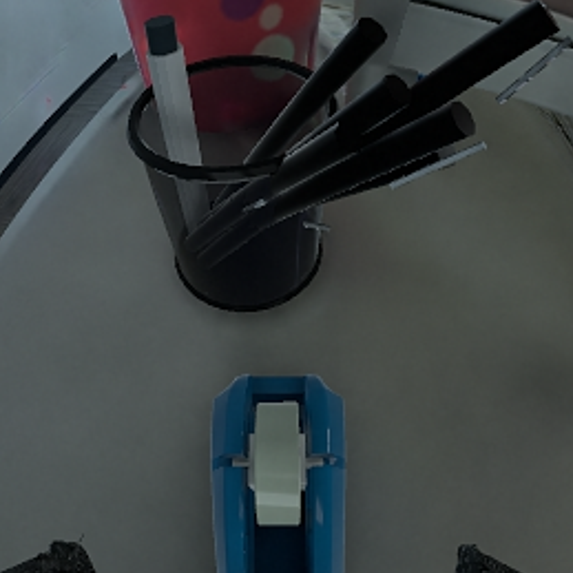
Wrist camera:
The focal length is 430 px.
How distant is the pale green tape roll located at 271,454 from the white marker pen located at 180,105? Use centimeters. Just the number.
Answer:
14.0
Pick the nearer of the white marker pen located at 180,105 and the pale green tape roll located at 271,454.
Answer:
pale green tape roll
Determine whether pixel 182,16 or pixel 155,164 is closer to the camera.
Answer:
pixel 155,164
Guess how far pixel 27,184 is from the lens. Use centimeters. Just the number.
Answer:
135.7
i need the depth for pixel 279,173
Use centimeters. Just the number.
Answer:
14.7
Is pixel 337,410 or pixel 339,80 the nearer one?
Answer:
pixel 339,80
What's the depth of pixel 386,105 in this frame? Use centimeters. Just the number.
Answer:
10.7
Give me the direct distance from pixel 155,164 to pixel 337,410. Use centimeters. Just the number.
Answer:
11.3
